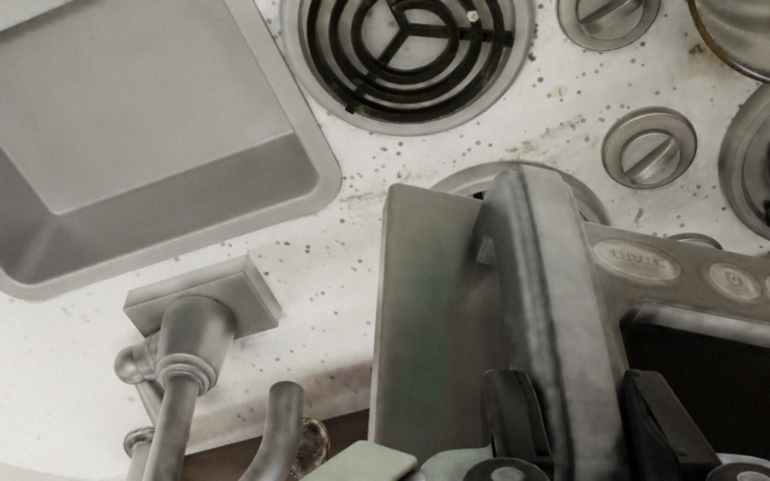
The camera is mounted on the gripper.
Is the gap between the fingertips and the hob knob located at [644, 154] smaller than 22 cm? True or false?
False
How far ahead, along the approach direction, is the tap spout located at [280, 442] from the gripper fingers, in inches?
10.4 in
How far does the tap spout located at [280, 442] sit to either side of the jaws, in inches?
3.6 in left
